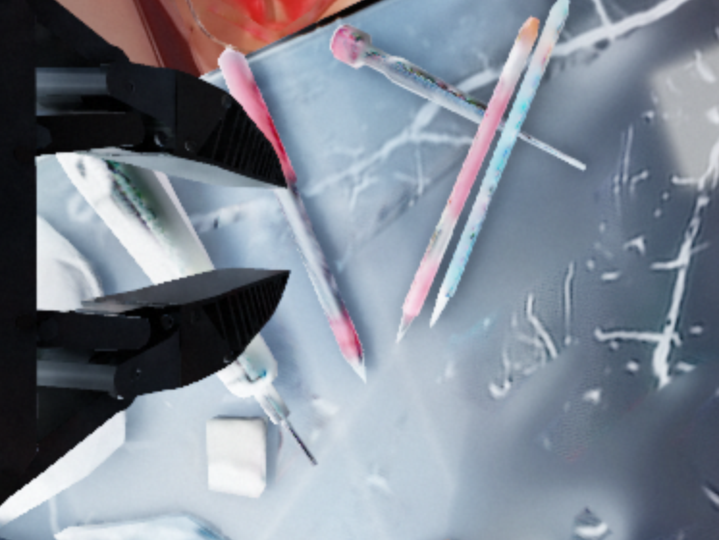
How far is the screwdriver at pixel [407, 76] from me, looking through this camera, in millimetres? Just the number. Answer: 192
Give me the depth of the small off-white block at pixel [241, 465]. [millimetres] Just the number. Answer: 261
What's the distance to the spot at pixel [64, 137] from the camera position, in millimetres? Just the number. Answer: 97
